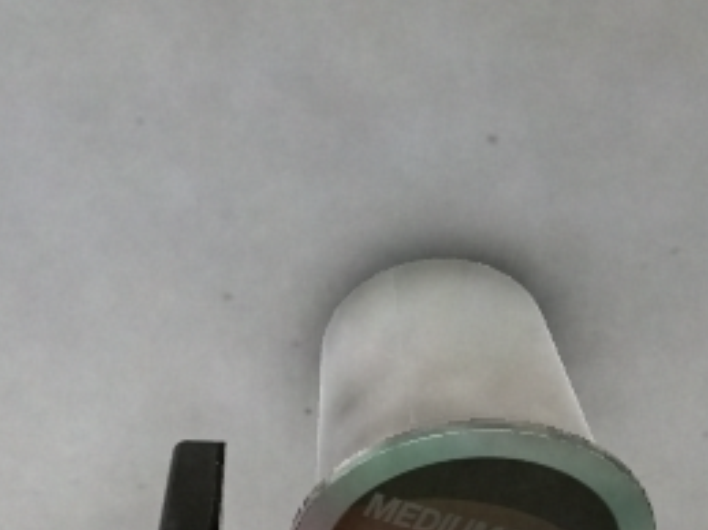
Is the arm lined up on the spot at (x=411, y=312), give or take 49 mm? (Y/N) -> Y.
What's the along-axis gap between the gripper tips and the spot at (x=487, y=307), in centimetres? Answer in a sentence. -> The spot at (x=487, y=307) lies ahead of the gripper tips, along the gripper axis, by 0.8 cm.
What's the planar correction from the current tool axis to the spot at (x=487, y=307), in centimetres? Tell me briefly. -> Go 0.4 cm right and 2.5 cm up.
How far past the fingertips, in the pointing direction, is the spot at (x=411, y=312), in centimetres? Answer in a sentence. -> The forward offset of the spot at (x=411, y=312) from the gripper's fingertips along the gripper's axis is 0.8 cm.
